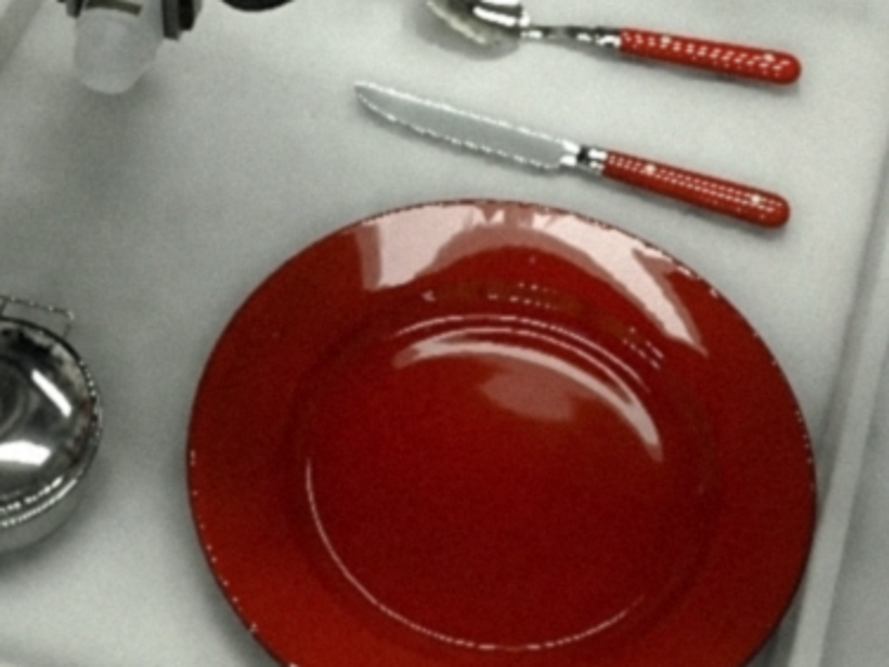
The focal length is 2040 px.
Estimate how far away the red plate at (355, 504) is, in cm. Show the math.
Actual size ~ 25.6 cm
Edge pixels: (186, 477), (815, 477)
Apparent size = 815 - 186 = 629 px
Depth = focal length * actual size / apparent size = 2040 * 25.6 / 629 = 83.0 cm
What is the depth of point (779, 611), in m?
0.80
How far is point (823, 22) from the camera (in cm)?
102.1
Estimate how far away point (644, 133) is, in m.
0.97
